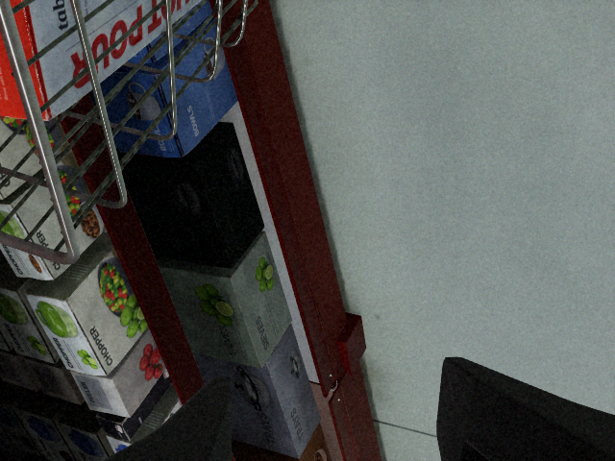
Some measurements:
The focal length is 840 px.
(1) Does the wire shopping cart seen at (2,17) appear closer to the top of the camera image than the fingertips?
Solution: yes
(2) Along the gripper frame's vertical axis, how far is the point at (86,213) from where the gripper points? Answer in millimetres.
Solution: down by 116
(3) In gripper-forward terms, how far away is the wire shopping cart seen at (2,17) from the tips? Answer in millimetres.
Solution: 245
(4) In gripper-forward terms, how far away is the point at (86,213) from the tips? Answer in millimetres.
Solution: 382
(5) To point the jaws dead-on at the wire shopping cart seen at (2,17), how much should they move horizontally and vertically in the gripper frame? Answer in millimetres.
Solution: left by 116, then up by 24
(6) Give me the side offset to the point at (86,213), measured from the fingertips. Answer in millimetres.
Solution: left by 115
